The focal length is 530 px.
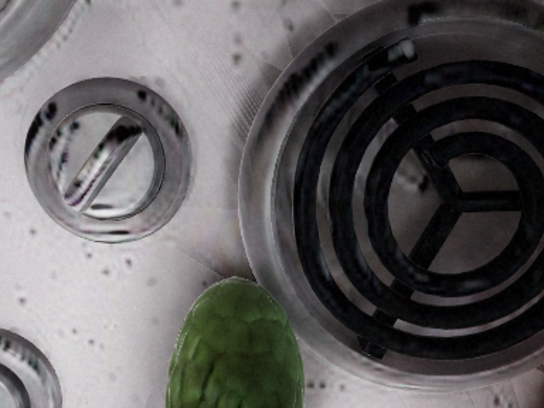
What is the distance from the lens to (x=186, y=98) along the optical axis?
0.168 metres

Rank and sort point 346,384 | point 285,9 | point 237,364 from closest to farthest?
point 237,364
point 285,9
point 346,384

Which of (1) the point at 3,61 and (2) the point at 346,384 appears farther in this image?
(2) the point at 346,384

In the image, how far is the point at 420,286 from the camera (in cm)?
16.3

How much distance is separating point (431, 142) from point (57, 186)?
11.4cm

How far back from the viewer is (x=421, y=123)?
15.5cm

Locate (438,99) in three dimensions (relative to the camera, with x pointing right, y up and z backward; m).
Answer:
(0.052, 0.033, -0.168)

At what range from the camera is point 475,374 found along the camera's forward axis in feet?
0.577

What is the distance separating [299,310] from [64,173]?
0.275ft

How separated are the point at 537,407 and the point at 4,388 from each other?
18.2 cm

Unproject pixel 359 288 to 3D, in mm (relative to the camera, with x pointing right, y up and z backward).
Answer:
(27, -26, -163)

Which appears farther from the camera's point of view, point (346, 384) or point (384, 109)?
point (346, 384)

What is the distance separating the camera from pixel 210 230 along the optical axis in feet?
0.574

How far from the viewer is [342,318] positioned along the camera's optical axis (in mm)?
165

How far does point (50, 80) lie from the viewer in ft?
0.538

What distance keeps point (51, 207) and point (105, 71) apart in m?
0.046

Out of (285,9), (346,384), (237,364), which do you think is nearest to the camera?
(237,364)

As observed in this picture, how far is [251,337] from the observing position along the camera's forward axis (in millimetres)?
147

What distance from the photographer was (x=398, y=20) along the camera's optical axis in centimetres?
15.6

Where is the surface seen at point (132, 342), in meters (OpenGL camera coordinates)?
(-0.047, -0.047, -0.180)

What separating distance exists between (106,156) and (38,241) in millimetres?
46
